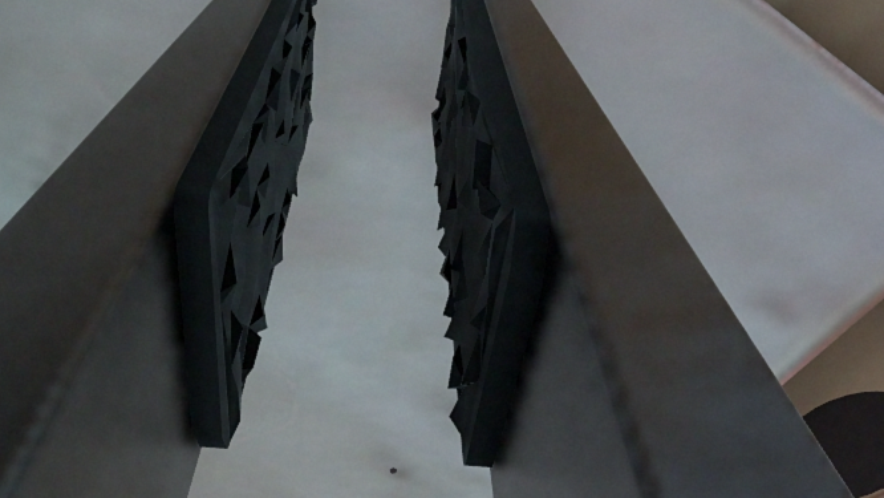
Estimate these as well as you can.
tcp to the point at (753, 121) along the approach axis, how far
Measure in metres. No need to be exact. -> 0.05 m
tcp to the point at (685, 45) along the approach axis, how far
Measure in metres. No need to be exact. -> 0.05 m
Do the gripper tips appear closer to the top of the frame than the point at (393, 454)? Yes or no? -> yes
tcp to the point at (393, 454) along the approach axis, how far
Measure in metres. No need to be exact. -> 0.03 m
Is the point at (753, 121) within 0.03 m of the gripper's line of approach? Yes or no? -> no
